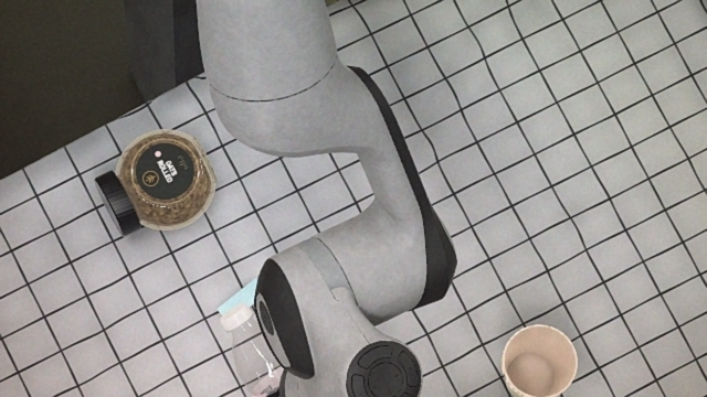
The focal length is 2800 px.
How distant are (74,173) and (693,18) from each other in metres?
0.663

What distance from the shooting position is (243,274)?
2.832 m

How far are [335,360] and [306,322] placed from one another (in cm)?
4.4

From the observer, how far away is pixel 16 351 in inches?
110.29

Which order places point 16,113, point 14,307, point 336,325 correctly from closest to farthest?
point 336,325
point 14,307
point 16,113

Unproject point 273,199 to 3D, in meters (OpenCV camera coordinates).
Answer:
(-0.082, 0.001, 2.852)

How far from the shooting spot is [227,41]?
2.235 meters

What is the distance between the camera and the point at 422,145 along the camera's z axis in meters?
2.874

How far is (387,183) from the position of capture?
240.3 centimetres

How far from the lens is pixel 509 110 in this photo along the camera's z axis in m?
2.887

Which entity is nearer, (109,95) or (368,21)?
(368,21)

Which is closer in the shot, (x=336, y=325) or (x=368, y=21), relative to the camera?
(x=336, y=325)

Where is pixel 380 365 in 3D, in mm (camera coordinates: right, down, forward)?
(23, 143, 2392)

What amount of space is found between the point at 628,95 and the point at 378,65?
10.25 inches

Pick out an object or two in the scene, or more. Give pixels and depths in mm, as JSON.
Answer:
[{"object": "clear jar", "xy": [169, 179], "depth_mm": 2779}, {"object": "paper cup", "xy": [535, 358], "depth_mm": 2820}]

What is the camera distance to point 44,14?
3626mm

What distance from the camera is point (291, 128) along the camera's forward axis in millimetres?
2282

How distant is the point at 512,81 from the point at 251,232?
0.314 metres
